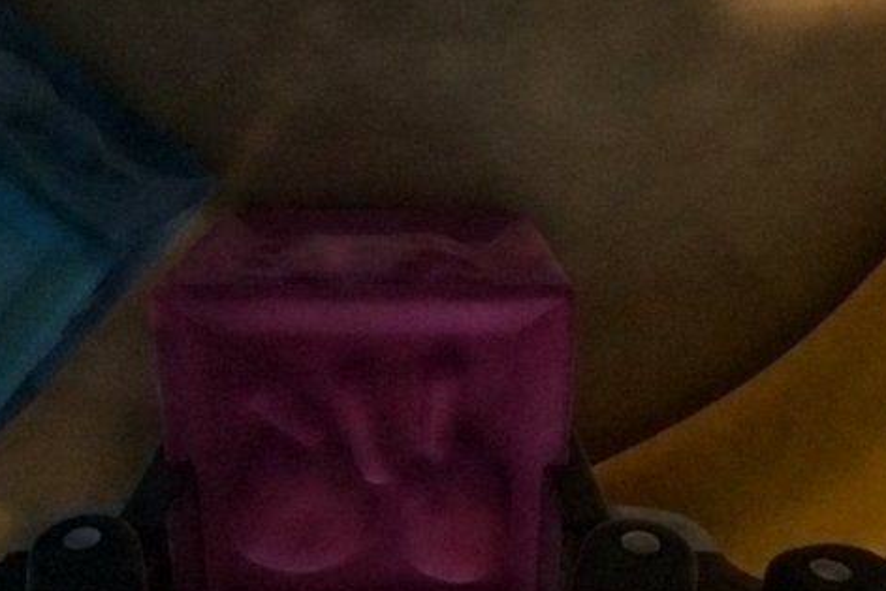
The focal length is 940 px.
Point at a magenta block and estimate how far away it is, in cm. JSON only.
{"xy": [333, 431], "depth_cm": 12.8}
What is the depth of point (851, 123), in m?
0.163
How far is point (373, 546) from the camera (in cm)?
13.5
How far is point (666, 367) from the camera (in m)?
0.179
